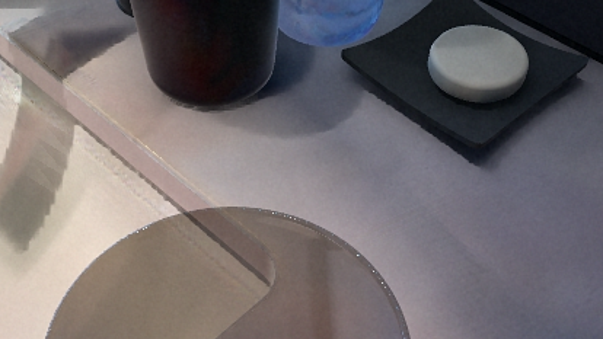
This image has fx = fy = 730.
**In the real world, how wide is the white round soap near <456, 60> (inches)? Leave out the unit.**
1.7

